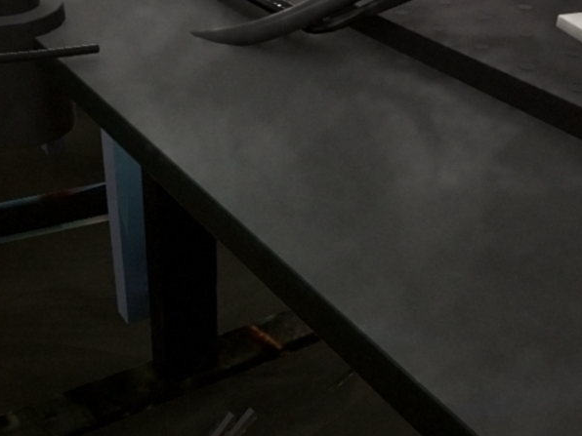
Question: depth check: point 429,283 beyond point 223,88?
a. Yes
b. No
Answer: b

Question: What depth does the camera see point 572,104 at?
a. 344 mm
b. 216 mm
c. 136 mm
Answer: a

Question: Guess how far point 369,79 is from the lens.
a. 145 mm
b. 238 mm
c. 88 mm
d. 389 mm
Answer: d

Question: In this picture, how far from the camera is point 450,126?
a. 241 mm
b. 353 mm
Answer: b

